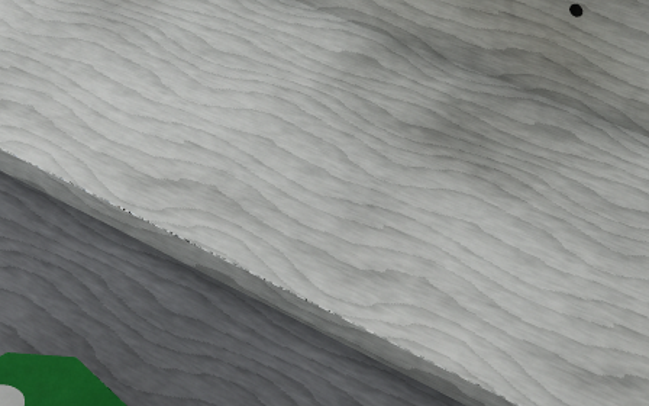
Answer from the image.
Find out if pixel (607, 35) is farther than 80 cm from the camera No
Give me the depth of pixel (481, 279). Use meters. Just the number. 0.367
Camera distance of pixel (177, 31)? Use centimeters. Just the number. 44.7
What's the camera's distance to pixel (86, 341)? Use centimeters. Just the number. 35.5
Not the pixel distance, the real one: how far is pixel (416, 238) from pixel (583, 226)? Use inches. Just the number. 1.7
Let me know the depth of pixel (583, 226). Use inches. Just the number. 15.2
